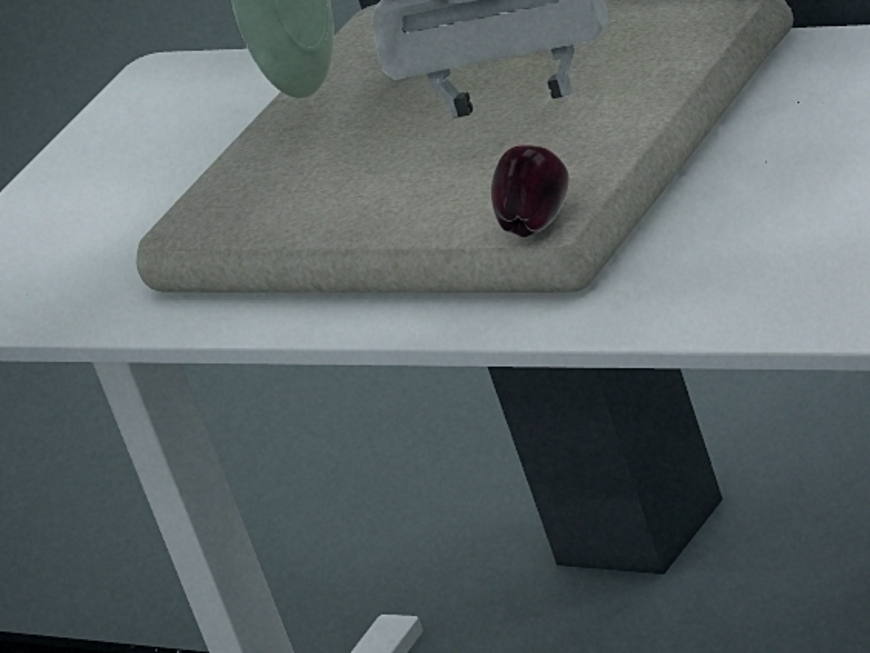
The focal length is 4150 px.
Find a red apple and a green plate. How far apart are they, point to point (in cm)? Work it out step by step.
Red apple: at (519, 204), depth ≈ 353.6 cm
Green plate: at (299, 10), depth ≈ 383.7 cm
Gap in the image plane ≈ 27.0 cm
Depth gap = 383.7 − 353.6 = 30.1 cm
Total distance = √(gap in the image plane² + depth gap²) = √(27.0² + 30.1²) = 40.4 cm
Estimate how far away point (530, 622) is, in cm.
448.8
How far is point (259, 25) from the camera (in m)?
3.778
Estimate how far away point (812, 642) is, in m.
4.297
